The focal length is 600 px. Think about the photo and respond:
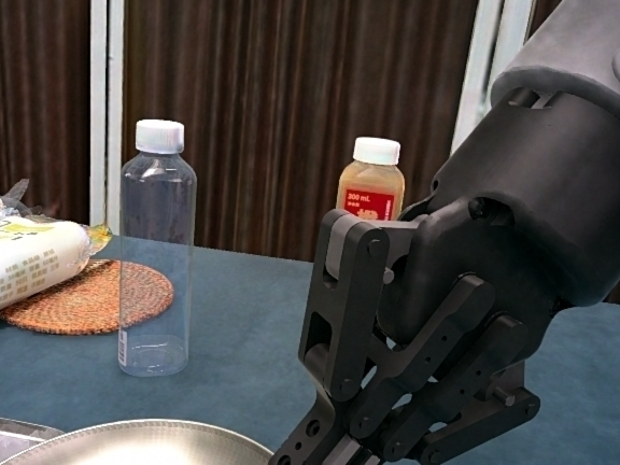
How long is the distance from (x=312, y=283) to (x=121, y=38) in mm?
691

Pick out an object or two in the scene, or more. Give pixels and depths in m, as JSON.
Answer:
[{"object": "clear water bottle", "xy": [156, 270], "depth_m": 0.398}]

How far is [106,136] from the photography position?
0.824 meters

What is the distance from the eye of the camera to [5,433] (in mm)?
315

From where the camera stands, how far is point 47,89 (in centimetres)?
79.5

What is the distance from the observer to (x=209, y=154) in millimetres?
795

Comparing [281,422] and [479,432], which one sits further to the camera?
[281,422]

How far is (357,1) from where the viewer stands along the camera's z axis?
0.670 metres

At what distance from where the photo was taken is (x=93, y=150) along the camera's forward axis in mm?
824

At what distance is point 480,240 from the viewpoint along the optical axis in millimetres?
206

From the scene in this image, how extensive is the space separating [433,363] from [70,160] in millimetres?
743

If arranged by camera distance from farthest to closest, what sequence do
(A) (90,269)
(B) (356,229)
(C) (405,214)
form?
1. (A) (90,269)
2. (C) (405,214)
3. (B) (356,229)

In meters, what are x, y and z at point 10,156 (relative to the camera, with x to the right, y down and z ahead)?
(-0.411, -0.104, 0.811)

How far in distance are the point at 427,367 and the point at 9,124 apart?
2.517 ft

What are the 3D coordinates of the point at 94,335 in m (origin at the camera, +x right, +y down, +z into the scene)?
(-0.171, 0.081, 0.470)

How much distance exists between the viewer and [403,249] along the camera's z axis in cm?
20.0

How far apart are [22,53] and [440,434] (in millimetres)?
761

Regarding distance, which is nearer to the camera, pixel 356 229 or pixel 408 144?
pixel 356 229
